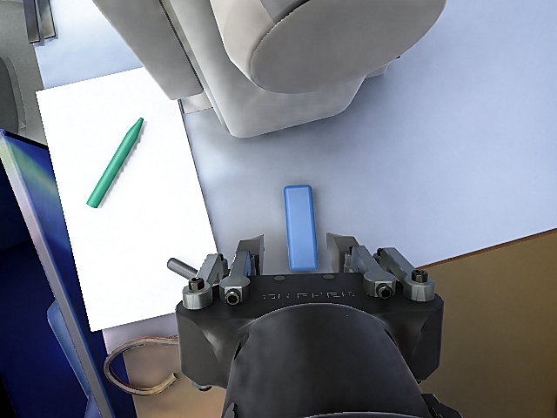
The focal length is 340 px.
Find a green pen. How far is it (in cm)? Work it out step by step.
Location: (114, 164)
Edge pixels: (91, 206), (142, 117)
Apparent size = sqrt((142 - 91)^2 + (206 - 117)^2) = 103 px
Real size: about 8.1 cm
Depth = focal length * real size / apparent size = 340 * 8.1 / 103 = 26.7 cm
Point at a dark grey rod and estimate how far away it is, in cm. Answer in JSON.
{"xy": [172, 263], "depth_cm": 26.3}
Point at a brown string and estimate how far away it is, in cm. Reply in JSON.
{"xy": [160, 387], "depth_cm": 26.5}
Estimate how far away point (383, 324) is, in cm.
9.7
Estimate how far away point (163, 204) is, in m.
0.276
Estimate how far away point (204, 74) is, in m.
0.166
